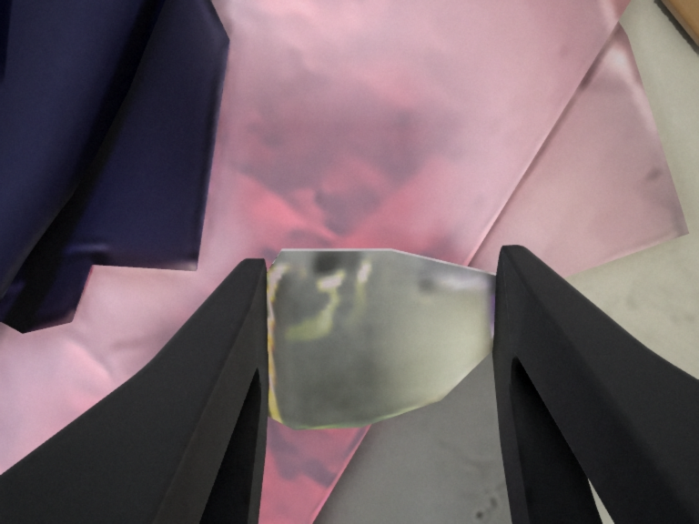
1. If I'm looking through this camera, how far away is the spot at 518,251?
Around 4 inches
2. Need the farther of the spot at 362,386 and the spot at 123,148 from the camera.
The spot at 123,148
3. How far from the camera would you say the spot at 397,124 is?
Around 6 inches
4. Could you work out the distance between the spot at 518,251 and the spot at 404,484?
Around 4 inches
